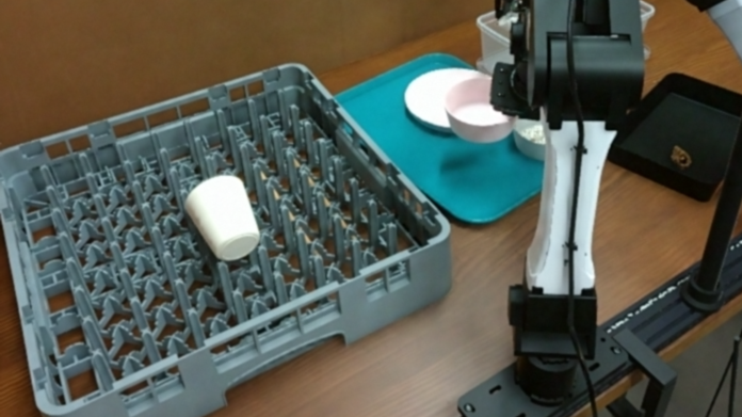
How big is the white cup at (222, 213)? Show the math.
Physical span ~ 10.3 cm
Opposite edges: (206, 181), (244, 255)
Apparent span = sqrt((244 - 206)**2 + (255 - 181)**2) = 83 px
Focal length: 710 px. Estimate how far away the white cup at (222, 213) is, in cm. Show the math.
Depth = focal length * physical span / apparent span = 710 * 10.3 / 83 = 88.1 cm
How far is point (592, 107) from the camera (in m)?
0.64
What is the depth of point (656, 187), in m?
1.11
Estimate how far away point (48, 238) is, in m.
0.99
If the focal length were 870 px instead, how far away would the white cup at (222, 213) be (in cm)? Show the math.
Depth = focal length * physical span / apparent span = 870 * 10.3 / 83 = 108.0 cm
